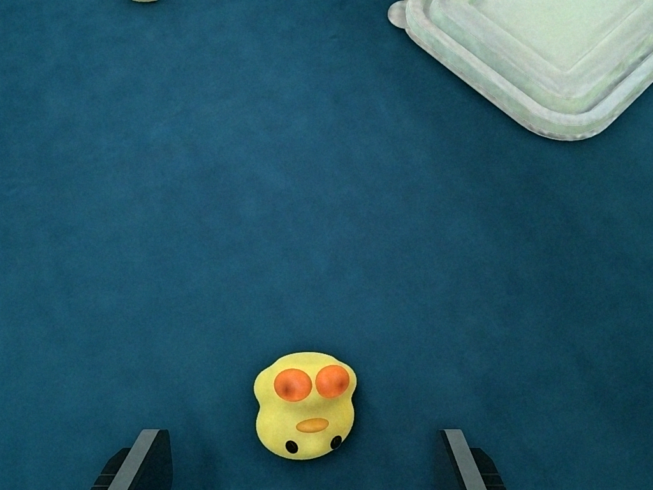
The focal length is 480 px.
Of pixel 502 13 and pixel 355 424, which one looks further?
pixel 502 13

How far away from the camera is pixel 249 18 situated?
255 millimetres

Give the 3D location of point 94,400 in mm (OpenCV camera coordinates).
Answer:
(-90, 60, 184)

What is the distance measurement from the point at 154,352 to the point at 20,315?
0.059 m

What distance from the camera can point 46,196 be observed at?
0.710ft

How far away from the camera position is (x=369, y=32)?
25.1 centimetres

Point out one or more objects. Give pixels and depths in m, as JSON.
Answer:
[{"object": "yellow toy duck", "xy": [310, 380], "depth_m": 0.157}]

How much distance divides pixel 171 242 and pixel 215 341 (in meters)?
0.048

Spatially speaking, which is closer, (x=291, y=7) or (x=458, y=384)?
(x=458, y=384)

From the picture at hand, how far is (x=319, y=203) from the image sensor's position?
0.215 meters

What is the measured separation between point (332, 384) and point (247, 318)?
0.054 m

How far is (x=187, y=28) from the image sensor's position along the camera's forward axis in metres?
0.253

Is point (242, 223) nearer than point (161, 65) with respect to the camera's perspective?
Yes

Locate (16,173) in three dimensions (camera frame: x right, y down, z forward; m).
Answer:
(-0.143, -0.033, 0.221)

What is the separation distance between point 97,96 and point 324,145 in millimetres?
116

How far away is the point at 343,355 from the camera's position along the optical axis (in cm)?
19.0

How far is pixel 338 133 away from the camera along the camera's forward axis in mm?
229

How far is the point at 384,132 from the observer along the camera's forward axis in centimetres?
22.9
